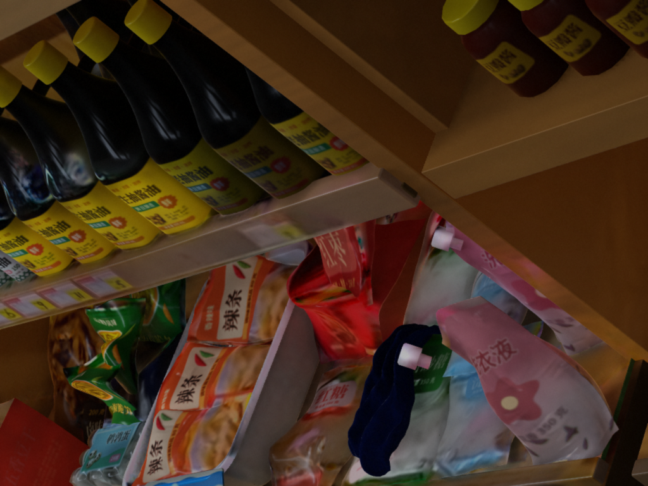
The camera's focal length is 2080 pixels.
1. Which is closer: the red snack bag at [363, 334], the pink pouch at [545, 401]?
pink pouch
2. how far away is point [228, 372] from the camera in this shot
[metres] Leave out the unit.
2.40
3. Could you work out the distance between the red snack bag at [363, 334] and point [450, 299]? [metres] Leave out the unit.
0.11
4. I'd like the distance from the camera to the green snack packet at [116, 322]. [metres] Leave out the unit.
2.60
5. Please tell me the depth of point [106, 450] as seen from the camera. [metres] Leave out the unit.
2.55
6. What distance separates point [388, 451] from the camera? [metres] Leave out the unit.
2.13
